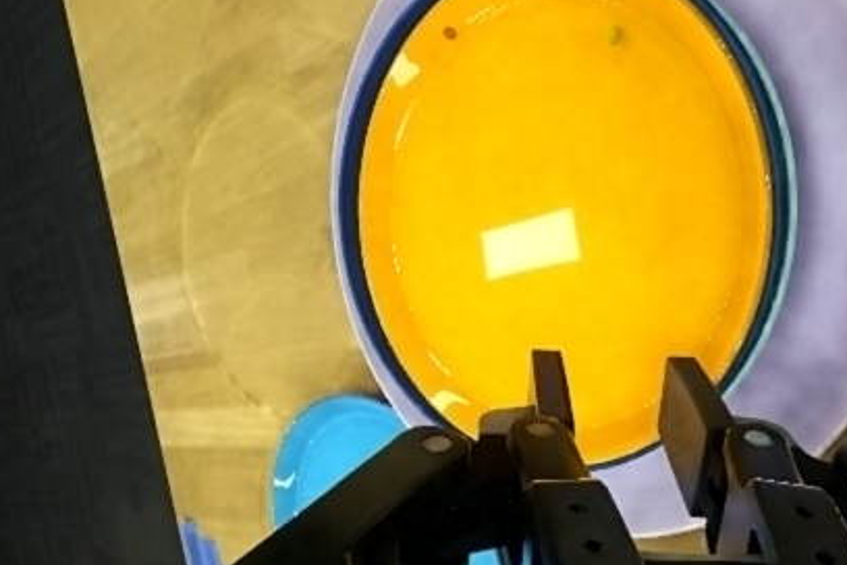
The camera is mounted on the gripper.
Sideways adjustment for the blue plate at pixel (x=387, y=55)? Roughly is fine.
7 cm to the left or so.

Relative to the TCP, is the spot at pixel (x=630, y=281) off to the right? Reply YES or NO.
YES

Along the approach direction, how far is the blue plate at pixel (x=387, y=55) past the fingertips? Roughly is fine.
About 14 cm along the axis.

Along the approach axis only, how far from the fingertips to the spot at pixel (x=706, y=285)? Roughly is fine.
5 cm along the approach axis.

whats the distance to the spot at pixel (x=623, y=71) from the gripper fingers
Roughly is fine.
The spot at pixel (x=623, y=71) is 11 cm away.

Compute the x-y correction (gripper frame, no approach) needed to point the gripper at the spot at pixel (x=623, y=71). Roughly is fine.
Shift 1 cm to the right and 7 cm up.

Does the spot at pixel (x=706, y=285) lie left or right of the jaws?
Right, no doubt.

